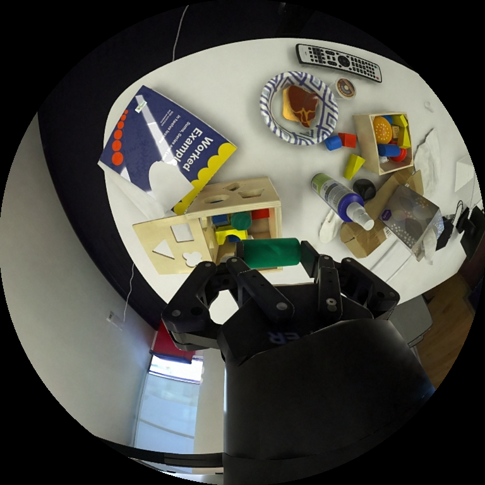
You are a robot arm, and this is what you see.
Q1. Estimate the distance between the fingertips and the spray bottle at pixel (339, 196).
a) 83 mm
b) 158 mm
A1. b)

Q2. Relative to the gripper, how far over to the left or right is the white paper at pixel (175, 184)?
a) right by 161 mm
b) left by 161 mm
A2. b)

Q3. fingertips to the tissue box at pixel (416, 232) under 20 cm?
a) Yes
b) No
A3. b)

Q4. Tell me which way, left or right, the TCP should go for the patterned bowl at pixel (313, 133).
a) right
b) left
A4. a)

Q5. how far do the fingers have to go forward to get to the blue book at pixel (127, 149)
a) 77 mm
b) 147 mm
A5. b)

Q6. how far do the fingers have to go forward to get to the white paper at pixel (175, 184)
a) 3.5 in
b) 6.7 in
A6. b)

